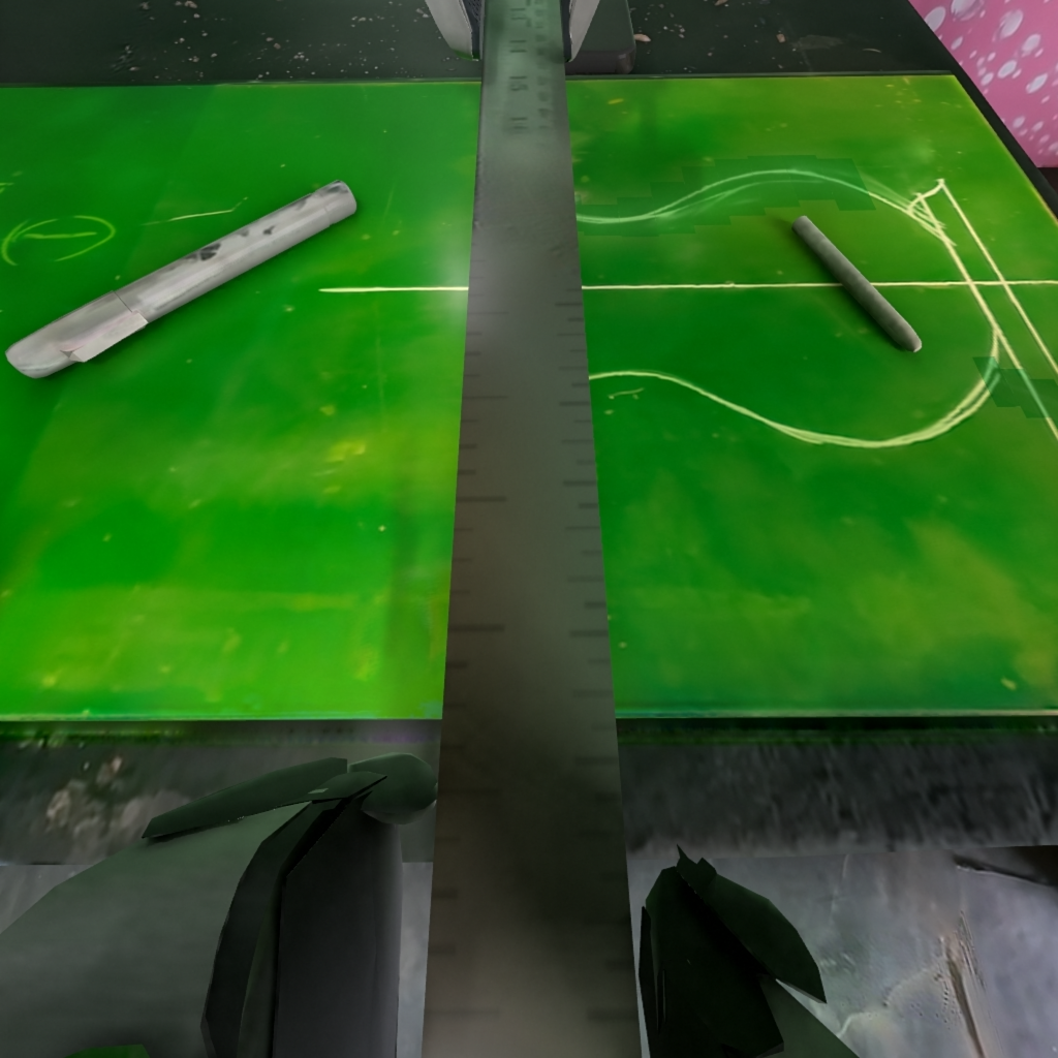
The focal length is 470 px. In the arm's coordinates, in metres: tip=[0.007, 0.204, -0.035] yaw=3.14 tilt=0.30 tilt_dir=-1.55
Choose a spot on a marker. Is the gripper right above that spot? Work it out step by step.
Marker: pixel (307, 210)
Where the gripper would land: (531, 857)
Error right in the picture: about -0.085 m
Error up in the picture: about 0.213 m
Picture right, in the arm's axes = (cos(yaw), sin(yaw)) = (cos(3.14), sin(3.14)) = (-1.000, 0.002)
Picture up, in the arm's axes = (-sin(yaw), cos(yaw)) = (-0.002, -1.000)
Move = error right * picture right + error up * picture up = -0.085 * (-1.000, 0.002) + 0.213 * (-0.002, -1.000) = (0.085, -0.213) m
Target = tip + move = (0.007, 0.204) + (0.085, -0.213) = (0.092, -0.009) m
Length of the move = sqrt(0.085^2 + (-0.213)^2) = 0.229 m
Lined up (within 0.02 m)? 0.229 >= 0.02, so no
